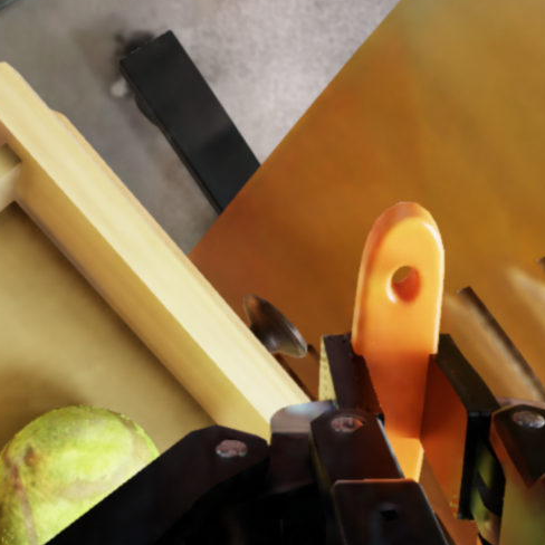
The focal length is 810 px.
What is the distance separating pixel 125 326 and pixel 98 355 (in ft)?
0.05

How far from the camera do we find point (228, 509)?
116 millimetres

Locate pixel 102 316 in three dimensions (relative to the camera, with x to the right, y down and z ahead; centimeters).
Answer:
(-6.9, 1.8, 33.1)

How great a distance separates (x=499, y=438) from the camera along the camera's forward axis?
0.12 metres

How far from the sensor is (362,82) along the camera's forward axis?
11.18 inches

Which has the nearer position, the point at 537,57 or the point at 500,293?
the point at 537,57

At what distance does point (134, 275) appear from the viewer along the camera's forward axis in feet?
0.80

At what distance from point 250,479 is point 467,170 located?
19.4 cm

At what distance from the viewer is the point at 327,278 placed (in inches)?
14.98

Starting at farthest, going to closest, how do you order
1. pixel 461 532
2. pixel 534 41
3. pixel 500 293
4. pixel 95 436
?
pixel 461 532 → pixel 500 293 → pixel 95 436 → pixel 534 41

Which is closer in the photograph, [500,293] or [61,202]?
[61,202]

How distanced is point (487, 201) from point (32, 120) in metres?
0.15

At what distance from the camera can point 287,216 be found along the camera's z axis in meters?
0.37

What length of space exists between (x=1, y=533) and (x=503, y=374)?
203 mm

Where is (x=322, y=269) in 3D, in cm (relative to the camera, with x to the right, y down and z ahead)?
(2.3, -0.1, 37.9)

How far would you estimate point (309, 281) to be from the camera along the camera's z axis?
39.2 cm

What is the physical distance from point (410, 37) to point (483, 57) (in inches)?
0.98

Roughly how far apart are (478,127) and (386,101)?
0.113 ft

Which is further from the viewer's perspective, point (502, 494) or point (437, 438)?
point (437, 438)

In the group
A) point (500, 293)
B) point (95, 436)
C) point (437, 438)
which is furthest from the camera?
point (500, 293)

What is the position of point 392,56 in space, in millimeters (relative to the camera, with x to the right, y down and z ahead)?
(40, -72, 268)

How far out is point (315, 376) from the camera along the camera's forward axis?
45.6cm

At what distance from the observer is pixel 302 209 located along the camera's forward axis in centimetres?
35.7
